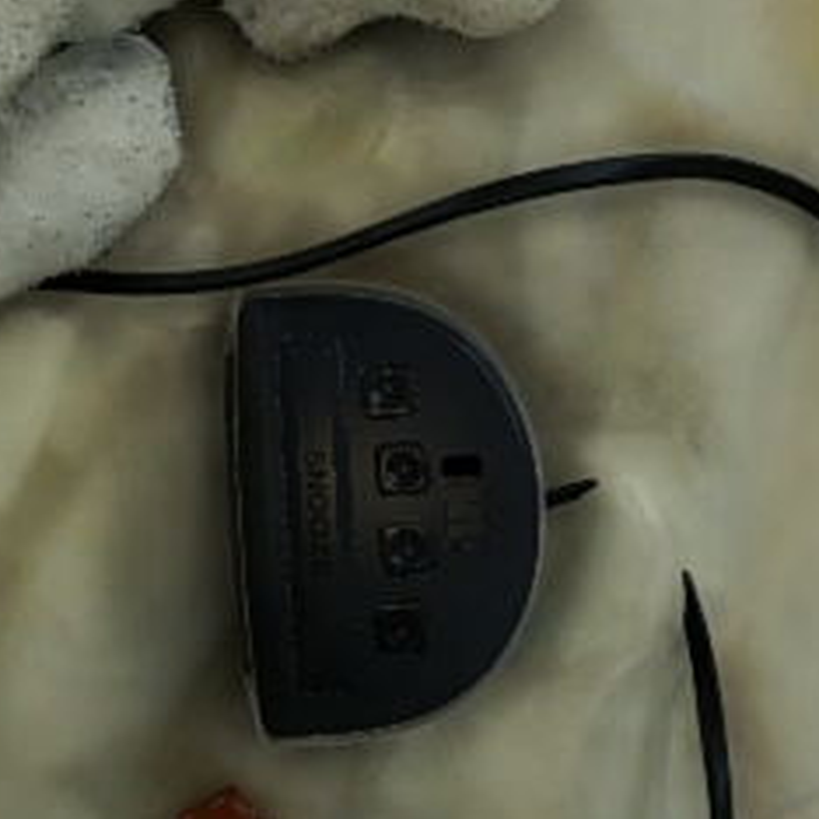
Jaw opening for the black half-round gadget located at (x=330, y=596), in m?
0.068 metres.
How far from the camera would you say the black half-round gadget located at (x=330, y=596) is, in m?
0.180 metres.
